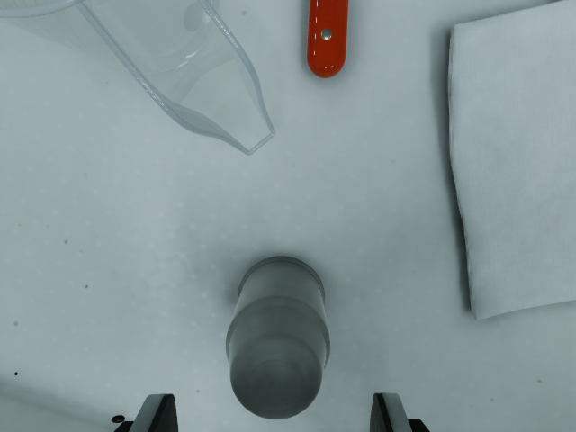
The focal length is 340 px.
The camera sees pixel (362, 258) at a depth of 17.5 cm.
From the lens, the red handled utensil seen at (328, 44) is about 14.9 cm away.
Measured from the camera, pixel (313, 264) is 17.5 cm away.
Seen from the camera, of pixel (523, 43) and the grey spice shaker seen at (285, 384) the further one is pixel (523, 43).
